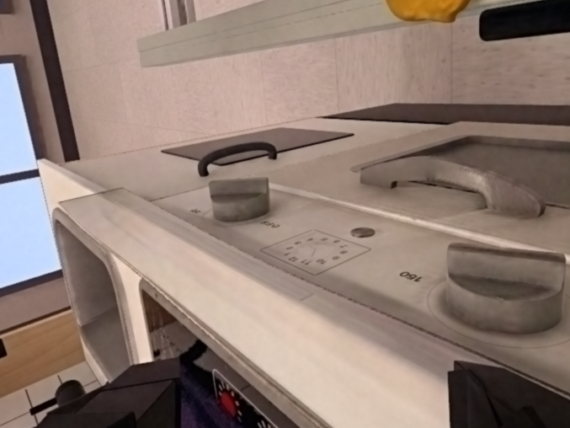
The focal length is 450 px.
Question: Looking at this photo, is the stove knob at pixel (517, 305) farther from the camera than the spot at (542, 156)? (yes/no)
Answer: no

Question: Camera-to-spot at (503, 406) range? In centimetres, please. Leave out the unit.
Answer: 7

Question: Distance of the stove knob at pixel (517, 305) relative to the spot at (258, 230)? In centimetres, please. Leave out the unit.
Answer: 15

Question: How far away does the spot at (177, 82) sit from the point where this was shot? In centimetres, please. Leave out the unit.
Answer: 172

